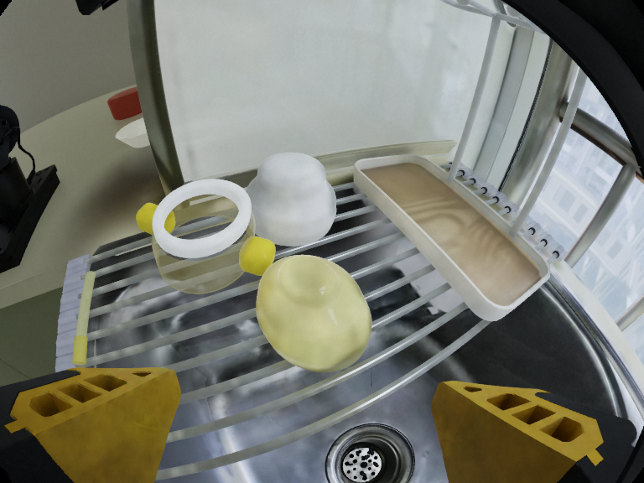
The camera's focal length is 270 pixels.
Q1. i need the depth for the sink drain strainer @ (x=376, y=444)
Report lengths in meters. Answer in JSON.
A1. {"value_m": 0.282}

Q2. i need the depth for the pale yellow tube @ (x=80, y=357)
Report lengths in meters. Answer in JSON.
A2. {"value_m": 0.112}

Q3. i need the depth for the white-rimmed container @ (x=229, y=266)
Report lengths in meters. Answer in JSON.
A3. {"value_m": 0.161}

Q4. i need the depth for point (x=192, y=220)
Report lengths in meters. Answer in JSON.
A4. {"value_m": 0.223}

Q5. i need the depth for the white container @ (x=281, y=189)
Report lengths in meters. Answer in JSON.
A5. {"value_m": 0.174}

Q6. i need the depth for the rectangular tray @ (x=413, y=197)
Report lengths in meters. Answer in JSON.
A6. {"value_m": 0.239}

